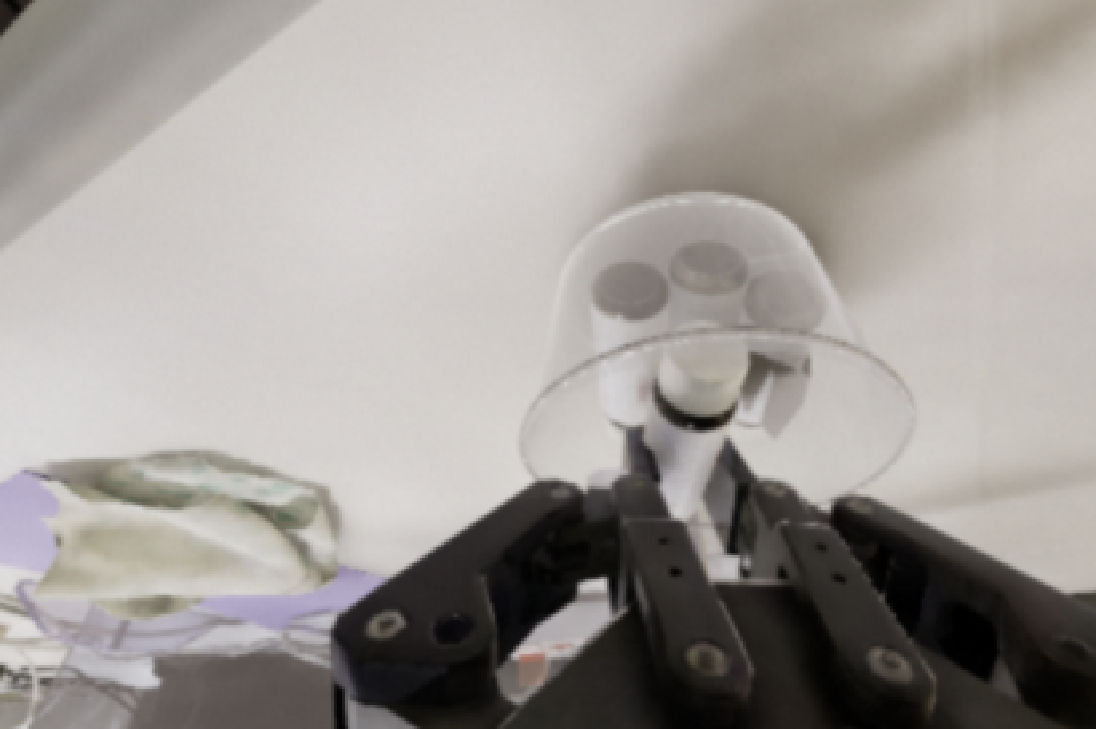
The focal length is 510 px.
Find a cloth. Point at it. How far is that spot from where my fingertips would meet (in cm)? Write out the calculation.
Where the fingertips would meet: at (674, 460), depth ~ 17.2 cm
Cloth: at (132, 554), depth ~ 35.5 cm
Ahead = object depth - fingertip depth = 35.5 - 17.2 = 18.3 cm
Right of the fingertips ~ -35.2 cm
Down from the fingertips ~ 10.1 cm
Distance = sqrt(ahead**2 + right**2 + down**2) = sqrt(18.3**2 + (-35.2)**2 + 10.1**2) = 40.9 cm
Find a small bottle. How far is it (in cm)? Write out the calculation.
Position in the image: (672, 447)
Opposite edges: (644, 443), (716, 462)
Apparent span = sqrt((716 - 644)**2 + (462 - 443)**2) = 74 px
True span ~ 2.1 cm
Depth = focal length * true span / apparent span = 510 * 2.1 / 74 = 14.5 cm
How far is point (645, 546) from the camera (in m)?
0.09
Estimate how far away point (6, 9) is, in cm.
75.1
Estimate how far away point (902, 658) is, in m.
0.07
